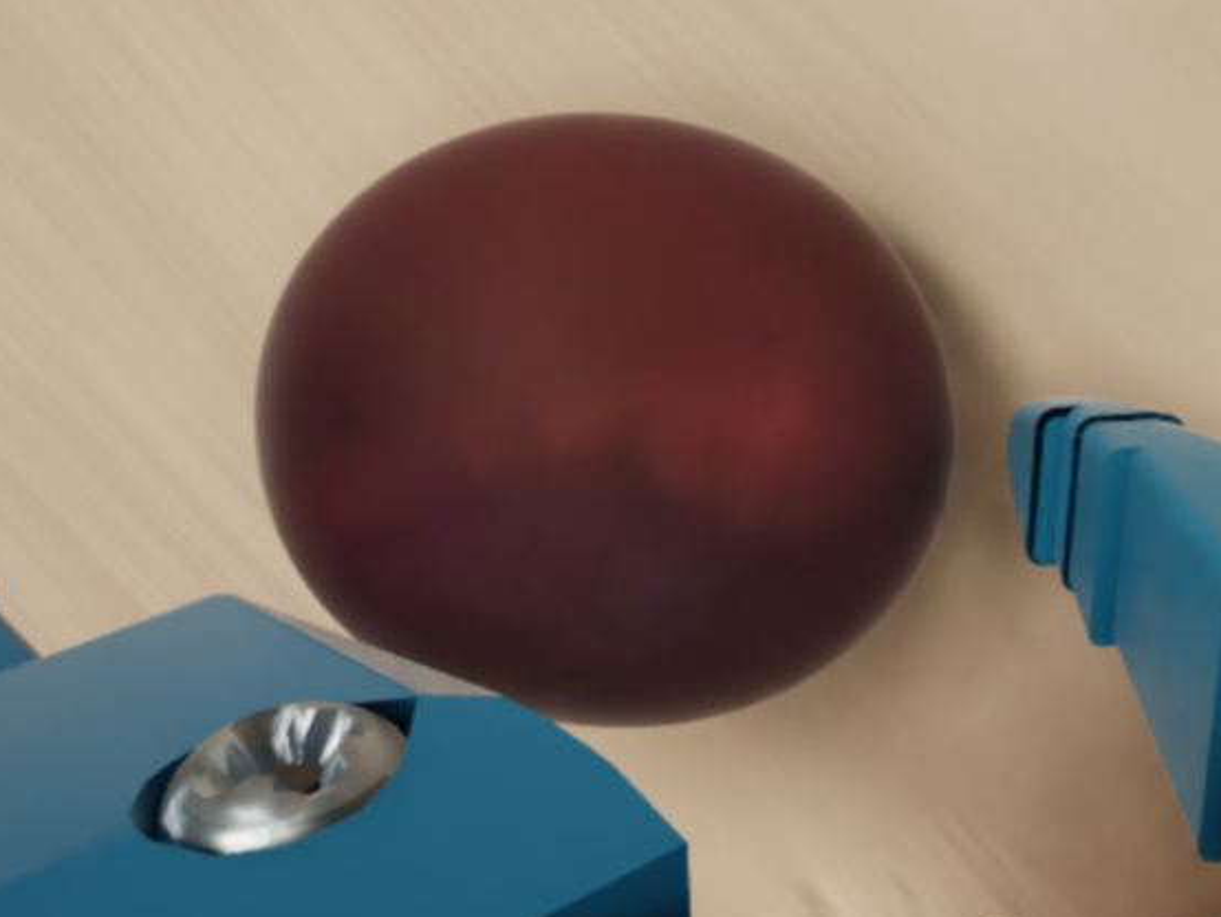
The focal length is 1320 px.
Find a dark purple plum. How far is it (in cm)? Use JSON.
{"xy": [673, 417], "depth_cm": 8.4}
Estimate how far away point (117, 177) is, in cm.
16.0
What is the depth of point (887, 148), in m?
0.120
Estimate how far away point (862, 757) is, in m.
0.141
